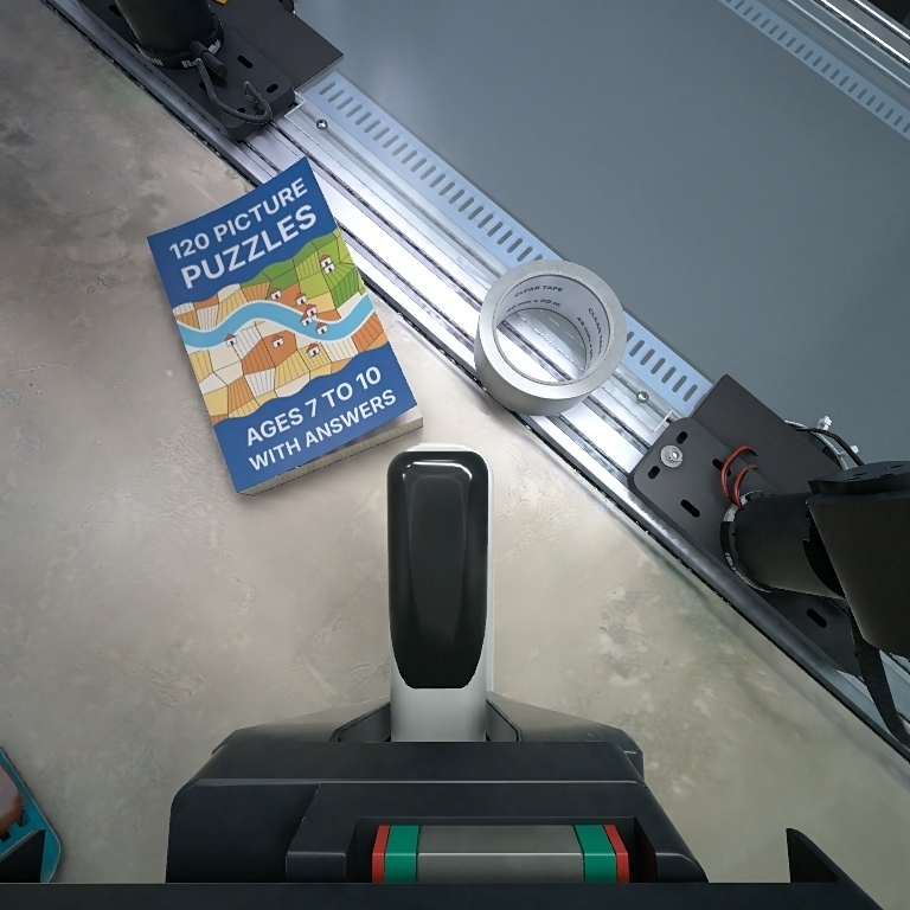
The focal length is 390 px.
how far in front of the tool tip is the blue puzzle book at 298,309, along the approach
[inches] It's 4.0 inches.
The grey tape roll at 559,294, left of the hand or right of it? Confirmed: right.
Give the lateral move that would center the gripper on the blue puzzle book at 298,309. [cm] Estimate: 9.8 centimeters left.
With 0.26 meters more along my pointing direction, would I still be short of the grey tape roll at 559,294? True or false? False.
